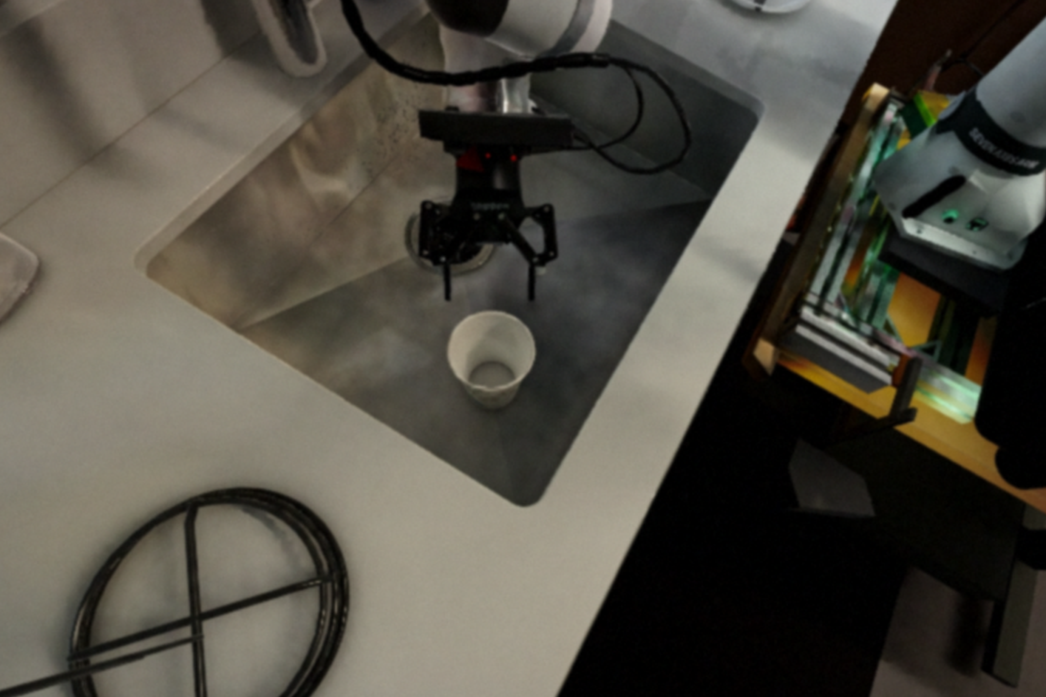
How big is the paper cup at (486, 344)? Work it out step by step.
Real span ≈ 9.3 cm
Edges: (466, 316), (517, 388)
Span in the image = sqrt((517 - 466)^2 + (388 - 316)^2) = 88 px
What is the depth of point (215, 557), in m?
0.348
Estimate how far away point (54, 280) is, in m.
0.400
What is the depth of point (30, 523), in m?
0.341
